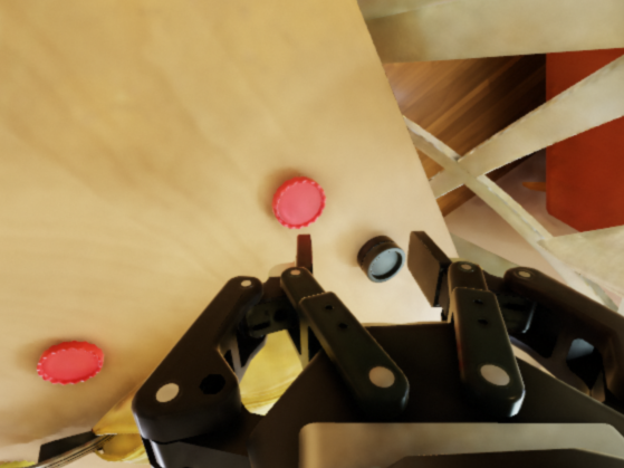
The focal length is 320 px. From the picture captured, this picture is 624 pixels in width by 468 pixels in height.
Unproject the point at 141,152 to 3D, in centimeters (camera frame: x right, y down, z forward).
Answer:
(-7.8, -3.7, 14.1)

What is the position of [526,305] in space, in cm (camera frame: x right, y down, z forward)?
(7.6, 2.5, 11.5)

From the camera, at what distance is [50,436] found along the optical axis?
214 millimetres

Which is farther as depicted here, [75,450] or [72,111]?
[75,450]

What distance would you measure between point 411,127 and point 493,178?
1292 mm

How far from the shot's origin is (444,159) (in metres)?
0.32

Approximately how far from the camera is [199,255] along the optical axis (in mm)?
182

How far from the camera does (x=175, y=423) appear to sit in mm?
69

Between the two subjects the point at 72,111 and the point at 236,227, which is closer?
the point at 72,111

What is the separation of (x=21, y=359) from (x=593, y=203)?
1.30 meters

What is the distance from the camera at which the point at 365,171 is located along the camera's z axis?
0.19 metres

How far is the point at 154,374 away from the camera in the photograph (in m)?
0.08

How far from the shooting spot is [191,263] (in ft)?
0.60

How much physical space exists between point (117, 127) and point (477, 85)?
125.9cm

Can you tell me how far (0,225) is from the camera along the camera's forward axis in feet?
0.44

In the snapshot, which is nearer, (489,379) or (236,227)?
(489,379)

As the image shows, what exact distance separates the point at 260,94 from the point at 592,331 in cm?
15.0
